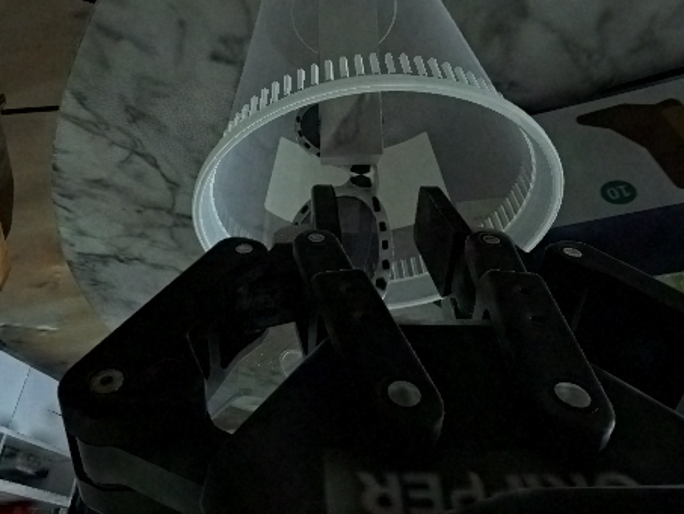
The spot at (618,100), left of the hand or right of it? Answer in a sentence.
For alignment with the spot at (618,100), the direction of travel is right.
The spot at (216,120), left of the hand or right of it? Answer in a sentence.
For alignment with the spot at (216,120), the direction of travel is left.
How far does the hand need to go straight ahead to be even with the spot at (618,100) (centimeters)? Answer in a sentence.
In the gripper's forward direction, the gap from the tips to the spot at (618,100) measures 11 cm.
